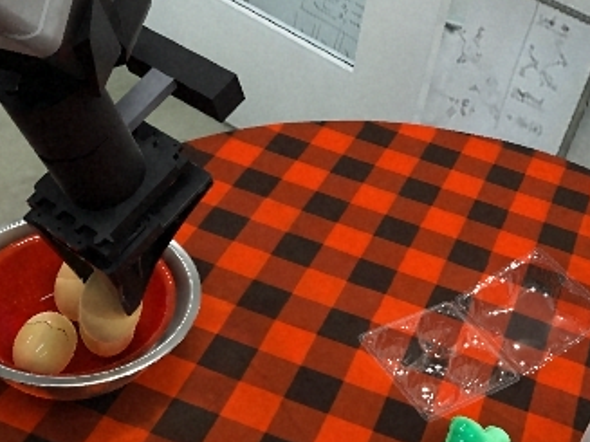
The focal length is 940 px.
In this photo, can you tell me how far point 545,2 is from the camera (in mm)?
1832

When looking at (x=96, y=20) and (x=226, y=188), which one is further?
(x=226, y=188)

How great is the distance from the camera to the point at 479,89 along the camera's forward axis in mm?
1998

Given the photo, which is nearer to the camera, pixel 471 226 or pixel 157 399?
pixel 157 399

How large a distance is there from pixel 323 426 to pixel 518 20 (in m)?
1.32

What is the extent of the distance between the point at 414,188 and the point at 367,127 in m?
0.12

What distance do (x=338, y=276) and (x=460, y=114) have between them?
1205 millimetres

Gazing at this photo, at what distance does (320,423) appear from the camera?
78.3 cm

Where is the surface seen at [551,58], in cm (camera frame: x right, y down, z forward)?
(52.0, -33.0, 186.9)

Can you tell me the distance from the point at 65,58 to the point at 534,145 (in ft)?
5.25

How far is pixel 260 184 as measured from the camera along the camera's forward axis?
1.02 metres

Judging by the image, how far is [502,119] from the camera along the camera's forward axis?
6.517ft

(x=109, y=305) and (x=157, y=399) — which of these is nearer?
(x=109, y=305)

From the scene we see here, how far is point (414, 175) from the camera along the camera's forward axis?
42.16 inches

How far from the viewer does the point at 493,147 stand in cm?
113.9

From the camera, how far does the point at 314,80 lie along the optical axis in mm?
2128

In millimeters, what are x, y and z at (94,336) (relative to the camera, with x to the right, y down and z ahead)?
(-147, 85, 703)
